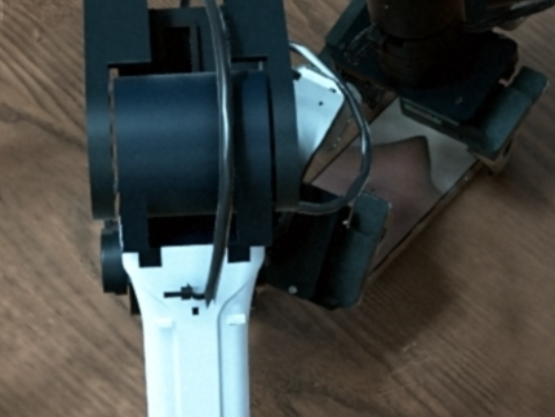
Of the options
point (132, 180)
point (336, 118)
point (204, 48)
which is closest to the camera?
point (132, 180)

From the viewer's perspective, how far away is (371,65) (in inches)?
64.64

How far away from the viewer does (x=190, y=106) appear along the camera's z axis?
3.709 ft

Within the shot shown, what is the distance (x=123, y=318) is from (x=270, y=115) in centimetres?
48.8

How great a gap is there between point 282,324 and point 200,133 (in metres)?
0.506

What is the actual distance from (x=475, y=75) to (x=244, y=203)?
0.512 metres

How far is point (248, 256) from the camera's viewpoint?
1164mm

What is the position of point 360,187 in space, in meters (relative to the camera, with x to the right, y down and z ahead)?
(0.045, -0.011, 1.439)

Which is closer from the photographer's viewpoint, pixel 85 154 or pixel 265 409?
pixel 265 409

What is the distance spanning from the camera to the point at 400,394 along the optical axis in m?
1.584

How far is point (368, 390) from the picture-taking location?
5.204ft

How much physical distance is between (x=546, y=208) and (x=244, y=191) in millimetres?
585

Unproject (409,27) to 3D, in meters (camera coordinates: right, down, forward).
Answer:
(0.079, -0.107, 1.569)

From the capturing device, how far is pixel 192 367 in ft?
3.944

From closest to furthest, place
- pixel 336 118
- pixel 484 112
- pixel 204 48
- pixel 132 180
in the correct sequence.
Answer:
pixel 132 180 < pixel 204 48 < pixel 336 118 < pixel 484 112

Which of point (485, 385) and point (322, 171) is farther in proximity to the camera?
point (322, 171)

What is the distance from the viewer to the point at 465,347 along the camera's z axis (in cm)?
161.0

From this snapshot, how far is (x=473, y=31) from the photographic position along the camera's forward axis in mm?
1598

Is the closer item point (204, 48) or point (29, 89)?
point (204, 48)

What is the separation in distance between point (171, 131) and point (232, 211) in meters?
0.050

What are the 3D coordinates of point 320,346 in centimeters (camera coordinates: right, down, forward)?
(2.6, 8.4, 160.9)

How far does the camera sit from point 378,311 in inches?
64.12

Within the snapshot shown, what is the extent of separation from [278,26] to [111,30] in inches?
2.91
